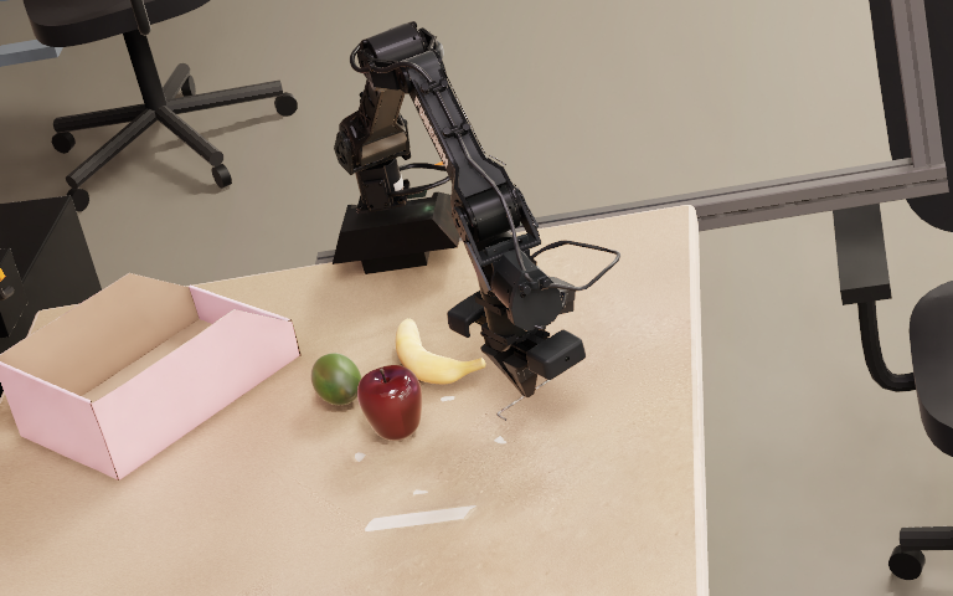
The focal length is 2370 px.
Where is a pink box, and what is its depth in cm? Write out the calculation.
Pixel: (168, 360)
Edges: (27, 439), (235, 300)
Size in pixels = √((235 - 27)² + (439 - 300)²) = 250 px
Physical size ≈ 32.2 cm
Distance = focal length × physical size / size in pixels = 2370 × 32.2 / 250 = 305.3 cm
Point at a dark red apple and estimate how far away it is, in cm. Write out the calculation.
Pixel: (390, 385)
Edges: (389, 365), (389, 440)
Size in pixels = 440 - 365 = 75 px
Physical size ≈ 8.8 cm
Distance = focal length × physical size / size in pixels = 2370 × 8.8 / 75 = 278.1 cm
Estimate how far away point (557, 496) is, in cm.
261.1
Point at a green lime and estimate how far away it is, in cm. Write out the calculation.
Pixel: (335, 371)
Edges: (329, 403), (342, 353)
Size in pixels = √((342 - 329)² + (403 - 353)²) = 52 px
Physical size ≈ 6.3 cm
Distance = focal length × physical size / size in pixels = 2370 × 6.3 / 52 = 287.1 cm
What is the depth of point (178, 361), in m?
2.85
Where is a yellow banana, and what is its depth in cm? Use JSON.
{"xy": [446, 366], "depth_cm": 284.2}
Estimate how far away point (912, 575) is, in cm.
385.8
